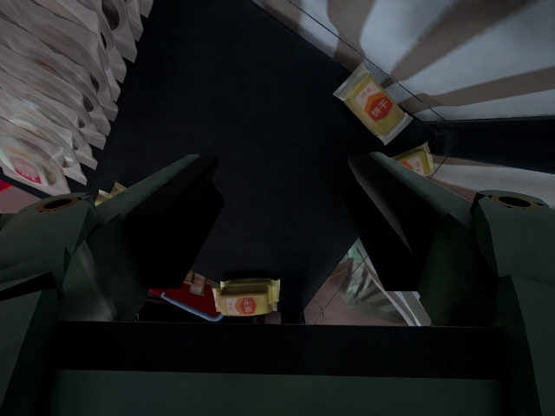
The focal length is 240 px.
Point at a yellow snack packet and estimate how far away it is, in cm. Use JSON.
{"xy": [232, 282], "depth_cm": 37.1}
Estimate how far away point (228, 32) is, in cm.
27.8
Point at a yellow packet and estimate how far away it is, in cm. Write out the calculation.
Position in the image: (385, 122)
Opposite edges: (347, 78), (400, 131)
Size in the image = √((400 - 347)² + (131 - 78)²) = 75 px
True size ≈ 9.1 cm
Distance from the camera = focal length · true size / size in the image = 240 · 9.1 / 75 = 29.1 cm
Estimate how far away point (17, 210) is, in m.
0.785
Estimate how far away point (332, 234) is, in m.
0.360
